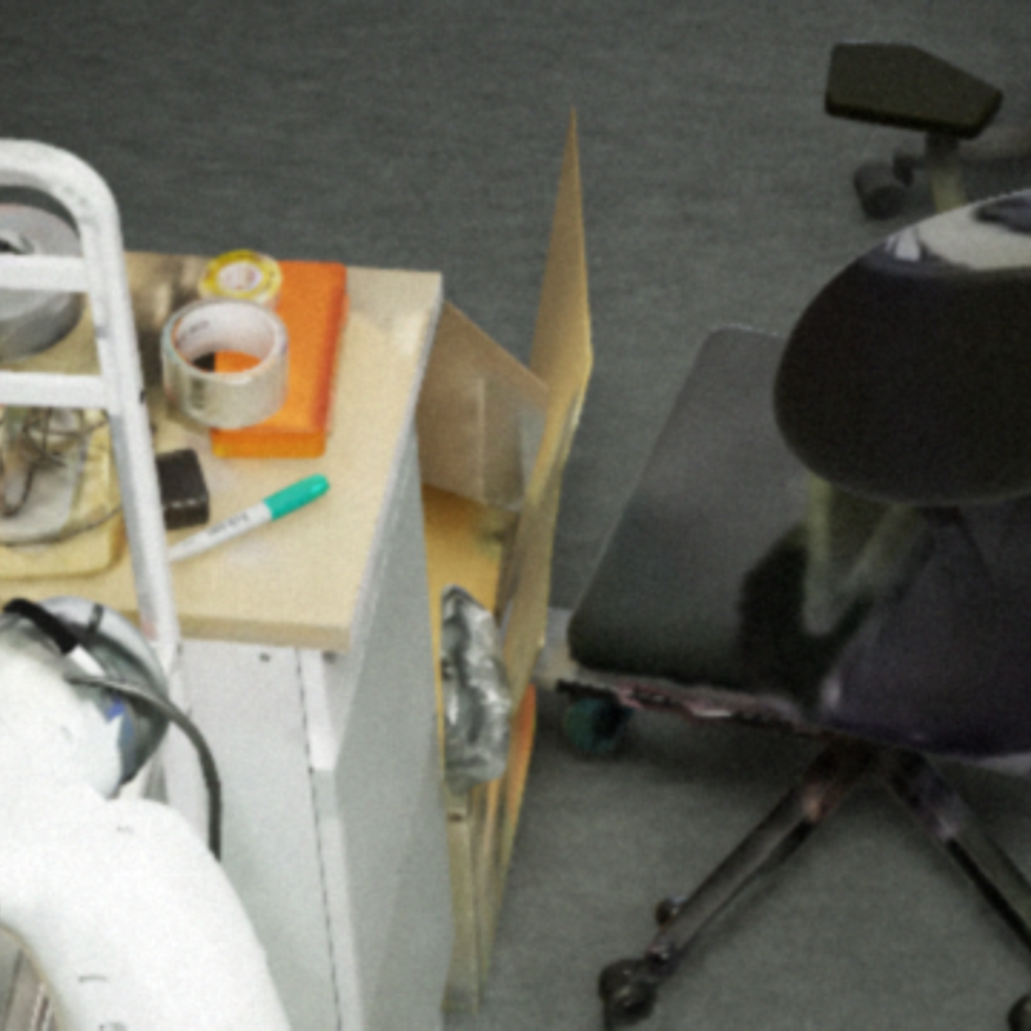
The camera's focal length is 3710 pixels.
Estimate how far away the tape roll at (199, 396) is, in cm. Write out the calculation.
True size ≈ 9.2 cm
Edges: (163, 362), (288, 362)
Apparent size = 288 - 163 = 125 px
Depth = focal length × true size / apparent size = 3710 × 9.2 / 125 = 273.1 cm
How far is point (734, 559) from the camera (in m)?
3.36
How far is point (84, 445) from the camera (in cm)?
277.2
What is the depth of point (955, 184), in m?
3.64
